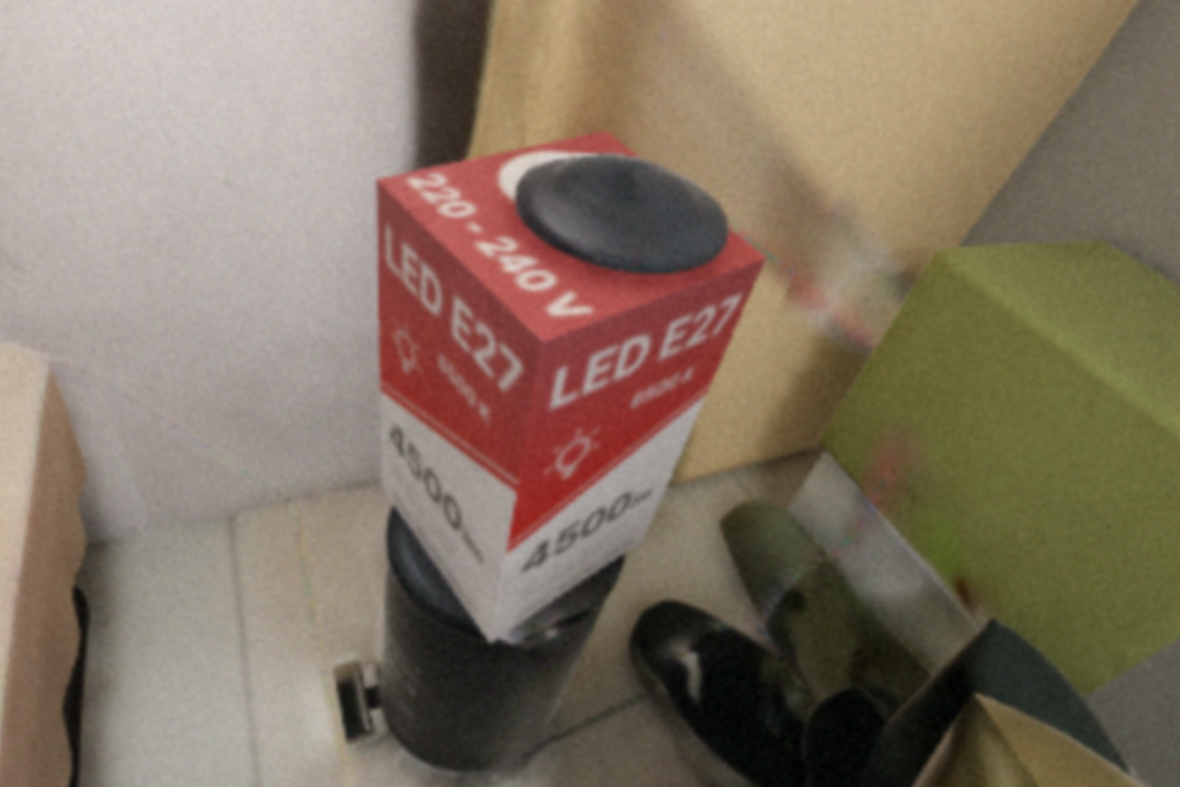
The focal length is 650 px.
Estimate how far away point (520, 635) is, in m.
0.408
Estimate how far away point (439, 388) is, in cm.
33.1
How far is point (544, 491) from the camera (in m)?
0.318
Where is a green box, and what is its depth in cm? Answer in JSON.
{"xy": [1163, 500], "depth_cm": 42.1}
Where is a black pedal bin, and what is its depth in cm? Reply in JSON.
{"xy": [505, 704], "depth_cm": 47.5}
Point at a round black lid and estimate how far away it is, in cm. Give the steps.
Location: (638, 214)
Edges: (516, 186), (726, 238)
Apparent size = sqrt((726 - 516)^2 + (238 - 186)^2) = 216 px
True size: about 10.3 cm
Depth = focal length * true size / apparent size = 650 * 10.3 / 216 = 31.0 cm
